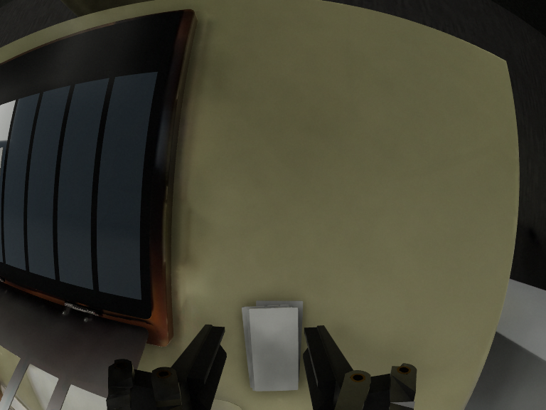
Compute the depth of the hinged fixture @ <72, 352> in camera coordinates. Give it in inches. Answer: Somewhere near 5.4 in.
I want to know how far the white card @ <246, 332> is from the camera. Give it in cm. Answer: Around 18.2 cm.
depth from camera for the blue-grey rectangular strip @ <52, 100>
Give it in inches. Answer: I'd say 6.8 in.
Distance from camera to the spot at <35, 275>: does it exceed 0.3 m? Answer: No
